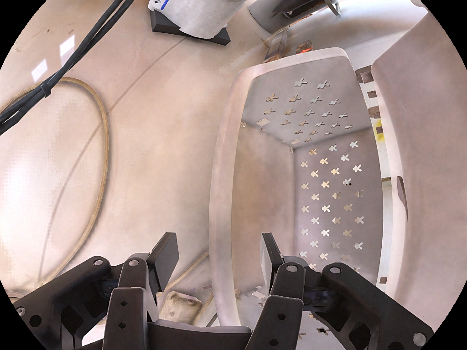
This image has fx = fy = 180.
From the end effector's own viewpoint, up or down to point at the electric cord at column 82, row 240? Down
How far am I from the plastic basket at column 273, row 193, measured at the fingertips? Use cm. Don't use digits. Twenty-three centimetres
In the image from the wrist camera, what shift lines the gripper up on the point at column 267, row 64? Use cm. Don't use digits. Right by five centimetres, up by seventeen centimetres
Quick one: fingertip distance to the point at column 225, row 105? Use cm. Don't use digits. Thirteen centimetres
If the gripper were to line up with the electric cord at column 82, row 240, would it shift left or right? Left
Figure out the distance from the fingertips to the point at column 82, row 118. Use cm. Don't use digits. Twenty centimetres
